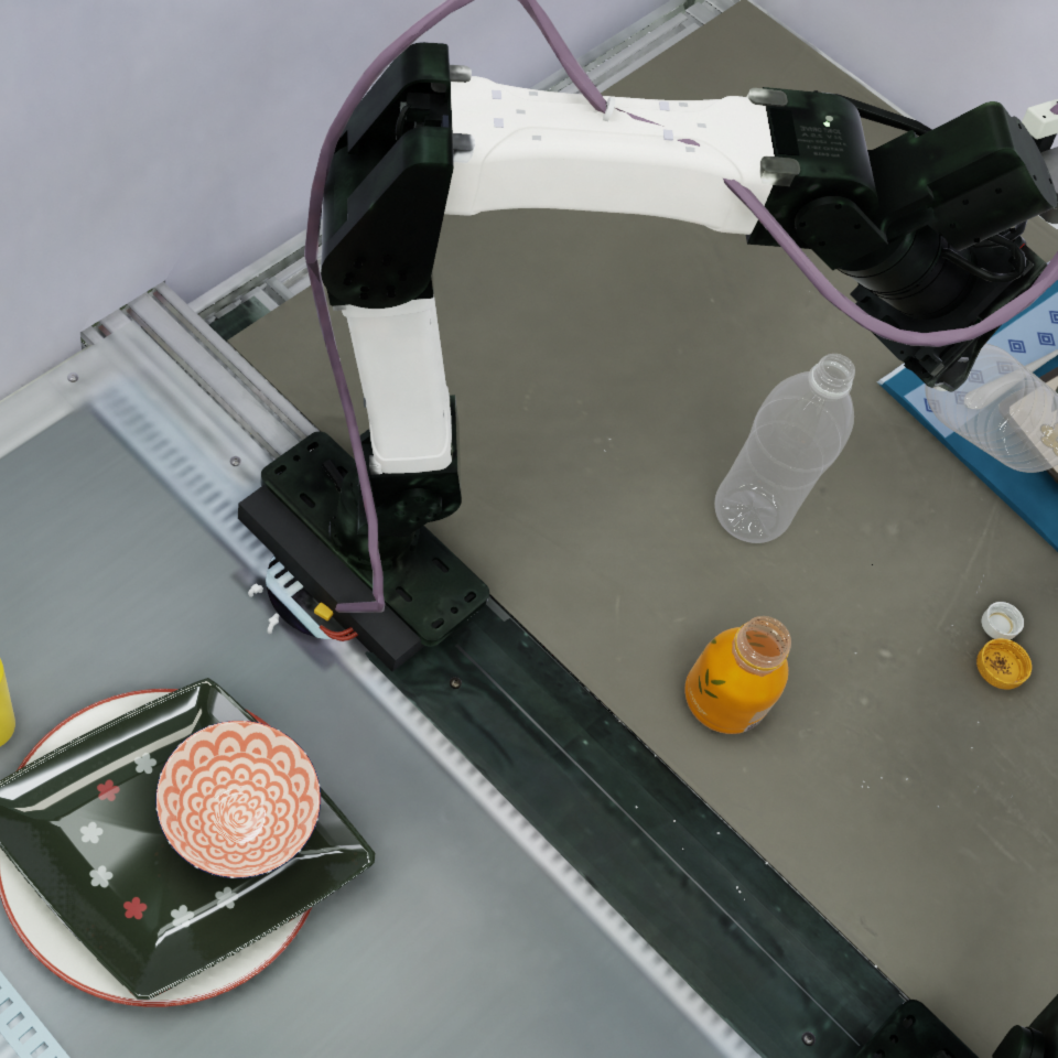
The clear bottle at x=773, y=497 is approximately 6.5 cm in width.
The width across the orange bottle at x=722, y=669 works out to 6.4 cm.
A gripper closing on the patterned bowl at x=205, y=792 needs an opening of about 11.1 cm.
